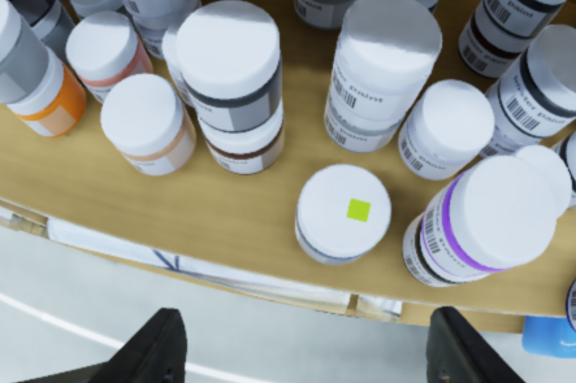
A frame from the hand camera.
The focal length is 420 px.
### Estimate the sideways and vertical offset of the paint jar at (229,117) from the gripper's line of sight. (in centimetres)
3.6 cm left / 0.3 cm up.

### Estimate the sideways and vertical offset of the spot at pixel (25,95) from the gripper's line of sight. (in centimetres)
16.8 cm left / 0.8 cm up.

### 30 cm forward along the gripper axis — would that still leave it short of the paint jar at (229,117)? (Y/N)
N.

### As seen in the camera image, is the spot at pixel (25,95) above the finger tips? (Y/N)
Y.

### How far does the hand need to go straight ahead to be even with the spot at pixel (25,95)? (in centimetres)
13.9 cm.

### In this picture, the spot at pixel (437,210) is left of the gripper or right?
Right.

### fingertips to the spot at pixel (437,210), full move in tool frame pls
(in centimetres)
5.8 cm right / 2.6 cm down / 7.9 cm forward.

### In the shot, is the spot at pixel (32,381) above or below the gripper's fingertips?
Below.

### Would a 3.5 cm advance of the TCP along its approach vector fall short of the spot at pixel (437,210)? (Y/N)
Y.

